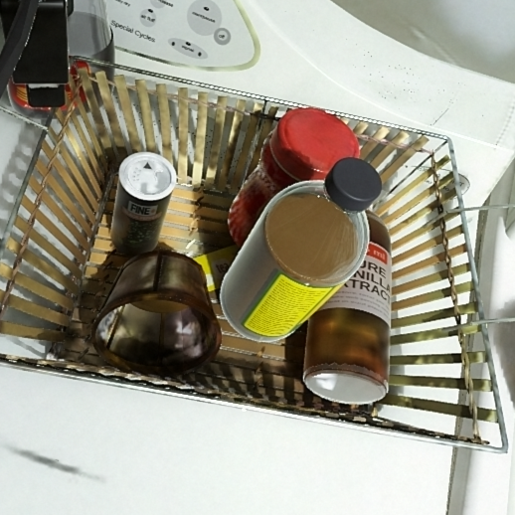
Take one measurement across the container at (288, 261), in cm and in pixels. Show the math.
Actual size: about 6.6 cm
Edge pixels: (250, 231), (332, 295)
Size in pixels = sqrt((332 - 250)^2 + (295 - 231)^2) = 104 px
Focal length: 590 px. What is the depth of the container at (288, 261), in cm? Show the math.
Depth = focal length * actual size / size in pixels = 590 * 6.6 / 104 = 37.4 cm
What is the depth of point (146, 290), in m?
0.39
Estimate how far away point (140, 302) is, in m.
0.46
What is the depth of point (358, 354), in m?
0.41
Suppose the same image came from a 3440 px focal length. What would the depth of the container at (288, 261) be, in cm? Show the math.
Depth = focal length * actual size / size in pixels = 3440 * 6.6 / 104 = 218.3 cm
